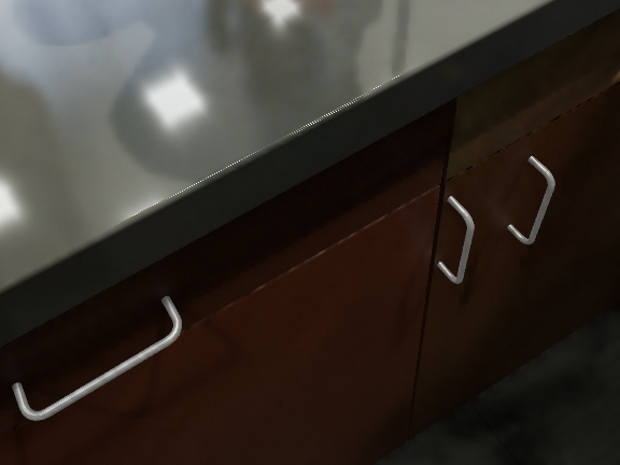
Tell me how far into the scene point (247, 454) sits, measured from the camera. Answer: Point (247, 454) sits about 68.9 cm away.
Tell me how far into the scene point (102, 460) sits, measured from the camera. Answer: Point (102, 460) sits about 51.4 cm away.
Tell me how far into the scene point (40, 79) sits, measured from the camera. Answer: Point (40, 79) sits about 37.0 cm away.
